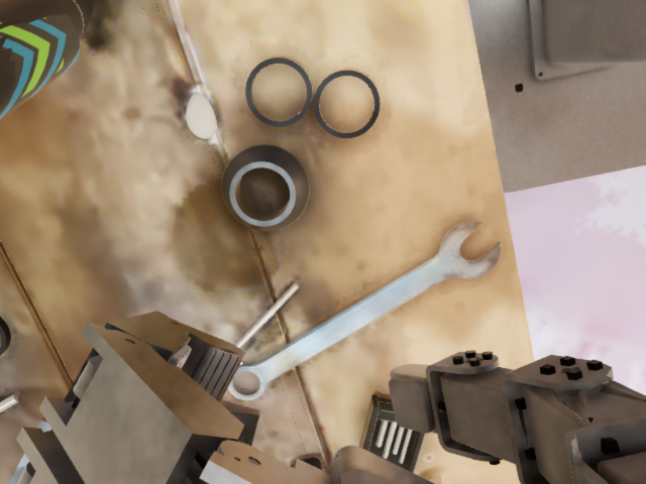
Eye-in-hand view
Please report the distance between the lens and the black spacer ring @ 261,119.
1. 0.867 meters
2. 0.278 meters
3. 0.158 meters
4. 0.491 meters

2. 0.278 meters

What's the camera depth reading for the black headset cover @ 291,162?
1. 0.162 meters
2. 0.092 meters
3. 0.282 meters
4. 0.493 meters

3. 0.282 meters

How far away does the silver combination wrench @ 357,318 sit from the point where this was shot?
1. 0.120 meters
2. 0.194 meters
3. 0.074 meters
4. 0.314 meters

4. 0.314 meters

I want to know how far the surface at 503,149 is from the camera.
1. 0.846 meters
2. 3.483 meters
3. 1.717 meters
4. 0.417 meters

1. 0.846 meters

What depth does the camera see the surface at 574,483 at?
1. 0.238 meters
2. 0.119 meters

2. 0.119 meters

Which is more close to camera, the surface at 338,460 or the surface at 571,26?
1. the surface at 338,460
2. the surface at 571,26

1. the surface at 338,460

Which is farther out, the surface at 195,116 or the surface at 375,465?
1. the surface at 195,116
2. the surface at 375,465

1. the surface at 195,116

Please tell me the depth of the surface at 157,366 as seen from the camera.
1. 0.263 meters
2. 0.129 meters

2. 0.129 meters

